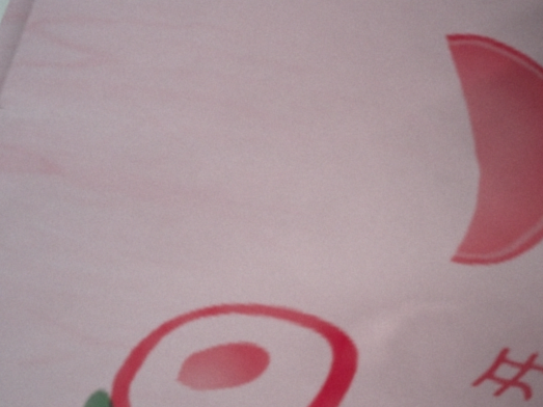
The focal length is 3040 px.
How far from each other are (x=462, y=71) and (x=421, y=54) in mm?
12

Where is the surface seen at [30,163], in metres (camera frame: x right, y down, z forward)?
(-0.058, -0.010, 0.728)

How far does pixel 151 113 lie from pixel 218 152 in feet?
0.068

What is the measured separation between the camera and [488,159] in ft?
2.338

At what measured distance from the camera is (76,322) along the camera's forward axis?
2.295ft

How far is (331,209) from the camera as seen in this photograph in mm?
712

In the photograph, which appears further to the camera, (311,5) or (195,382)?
(311,5)

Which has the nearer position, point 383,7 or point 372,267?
point 372,267

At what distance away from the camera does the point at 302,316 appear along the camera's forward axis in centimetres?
69.7

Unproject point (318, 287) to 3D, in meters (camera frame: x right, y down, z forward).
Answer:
(0.011, 0.019, 0.700)

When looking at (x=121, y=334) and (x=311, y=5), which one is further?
(x=311, y=5)

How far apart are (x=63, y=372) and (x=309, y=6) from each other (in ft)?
0.390

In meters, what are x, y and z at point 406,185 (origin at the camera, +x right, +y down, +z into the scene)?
(0.032, -0.004, 0.712)

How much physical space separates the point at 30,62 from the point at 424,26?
97 millimetres

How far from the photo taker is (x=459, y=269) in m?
0.698

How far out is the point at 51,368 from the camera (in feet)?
2.272

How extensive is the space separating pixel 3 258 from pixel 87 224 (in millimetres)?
21

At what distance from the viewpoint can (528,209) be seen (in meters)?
0.702

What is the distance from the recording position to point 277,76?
2.417 ft

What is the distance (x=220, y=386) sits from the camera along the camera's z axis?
2.258 feet

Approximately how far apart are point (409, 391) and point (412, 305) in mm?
21
